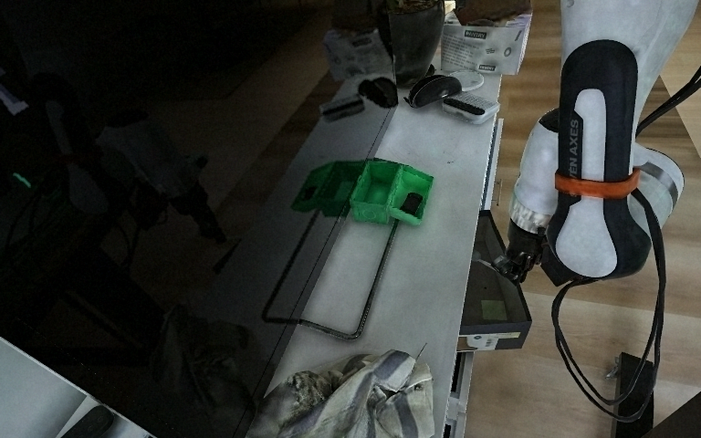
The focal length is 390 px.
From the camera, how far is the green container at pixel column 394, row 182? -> Somewhere near 837 mm.
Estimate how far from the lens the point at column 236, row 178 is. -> It's 469 mm away.
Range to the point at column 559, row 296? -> 524 mm, roughly.
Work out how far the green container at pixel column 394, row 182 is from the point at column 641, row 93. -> 521 mm
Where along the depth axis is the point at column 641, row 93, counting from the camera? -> The camera is 342 mm from the point at column 641, row 93.
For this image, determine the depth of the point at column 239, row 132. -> Depth: 466 mm.
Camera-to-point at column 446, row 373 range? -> It's roughly 600 mm from the lens.
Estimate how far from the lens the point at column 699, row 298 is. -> Maybe 1241 mm.
